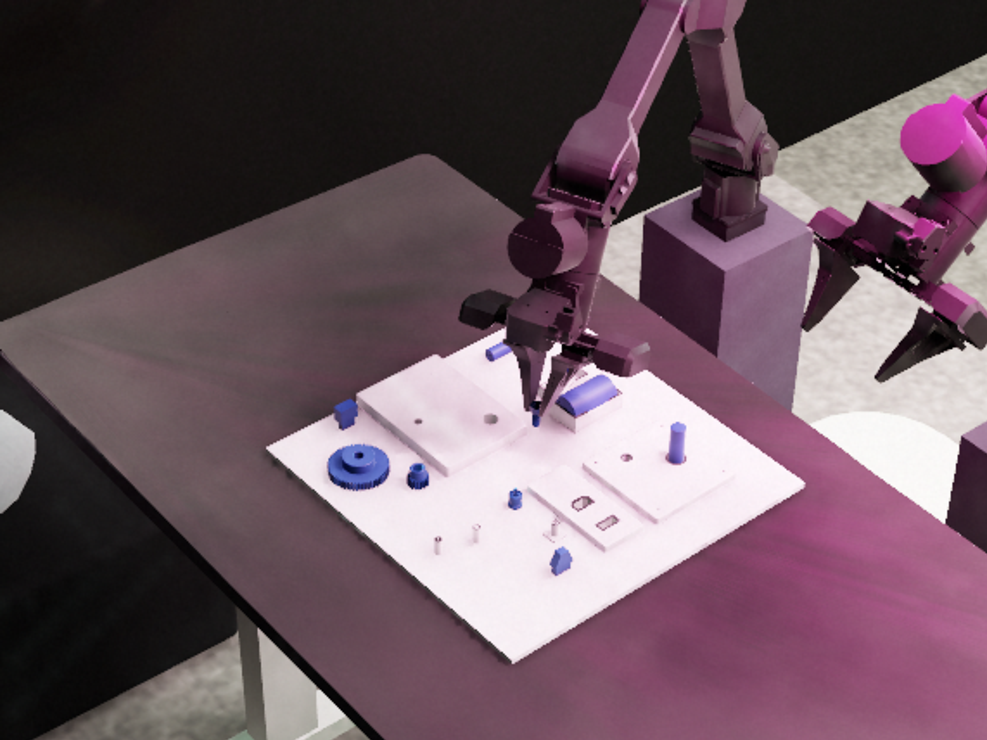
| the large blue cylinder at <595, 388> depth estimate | 2.3 m. |
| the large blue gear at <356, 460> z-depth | 2.2 m. |
